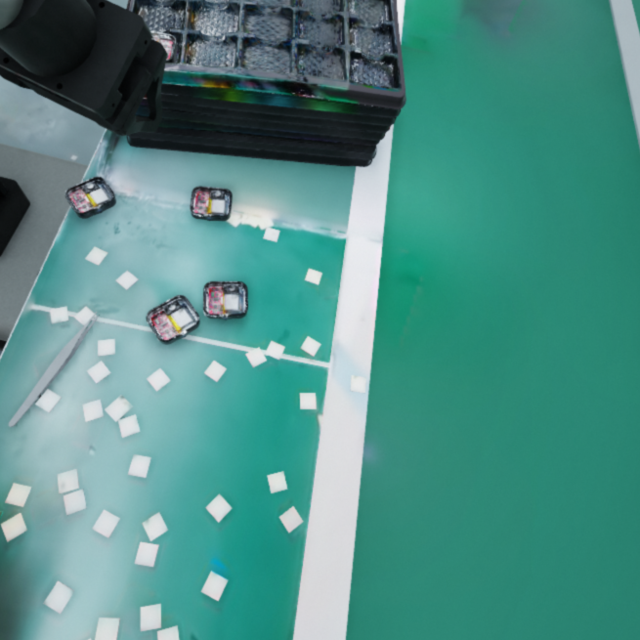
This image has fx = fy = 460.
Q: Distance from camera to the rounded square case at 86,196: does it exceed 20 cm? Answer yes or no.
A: yes
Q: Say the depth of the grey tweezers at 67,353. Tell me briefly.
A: About 40.8 cm from the camera.
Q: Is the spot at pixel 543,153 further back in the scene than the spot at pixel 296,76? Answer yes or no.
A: yes
